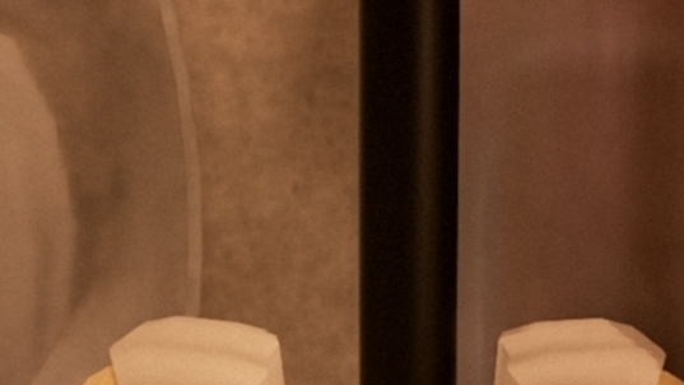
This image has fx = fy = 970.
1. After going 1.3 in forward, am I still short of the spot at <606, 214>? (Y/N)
N
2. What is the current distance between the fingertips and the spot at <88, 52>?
about 43.0 cm
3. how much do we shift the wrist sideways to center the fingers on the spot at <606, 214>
2.7 cm right
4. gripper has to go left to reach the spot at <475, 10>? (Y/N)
N
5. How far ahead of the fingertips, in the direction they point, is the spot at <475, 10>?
about 8.7 cm
